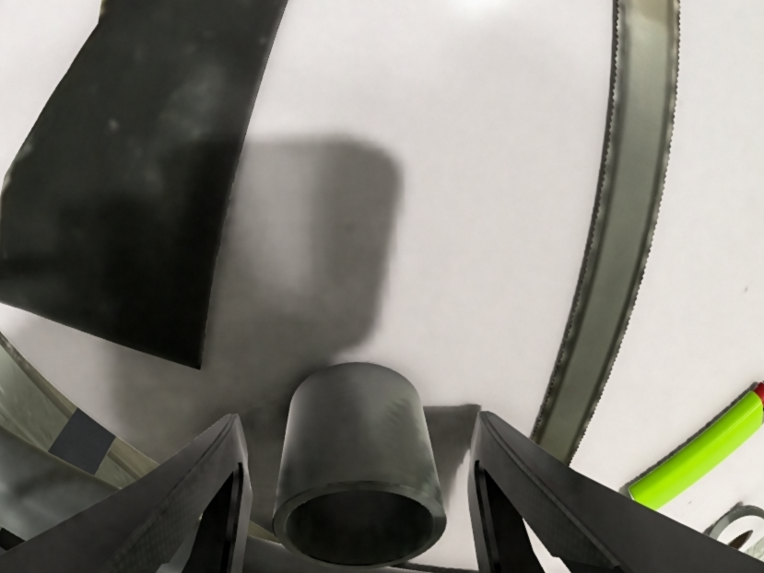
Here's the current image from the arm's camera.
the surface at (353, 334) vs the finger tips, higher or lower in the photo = higher
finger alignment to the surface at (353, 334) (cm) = left 0.0 / up 2.6
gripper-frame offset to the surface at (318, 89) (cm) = left 0.6 / up 7.7 / forward 0.6
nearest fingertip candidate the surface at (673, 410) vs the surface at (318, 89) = surface at (318, 89)
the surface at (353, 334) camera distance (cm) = 9.0
